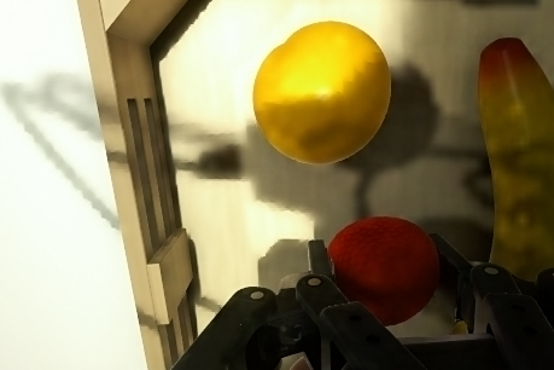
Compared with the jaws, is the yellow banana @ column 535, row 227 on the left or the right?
right
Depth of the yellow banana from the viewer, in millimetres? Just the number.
182
